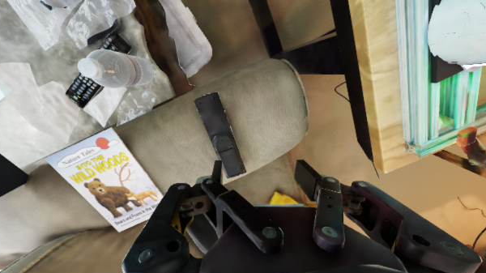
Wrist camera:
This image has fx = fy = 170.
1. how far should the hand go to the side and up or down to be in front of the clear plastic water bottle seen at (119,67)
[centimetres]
21.1 left / 10.7 up
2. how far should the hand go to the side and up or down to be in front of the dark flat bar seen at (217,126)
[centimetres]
5.2 left / 0.0 up
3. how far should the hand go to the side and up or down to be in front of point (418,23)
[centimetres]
27.4 right / 17.1 up
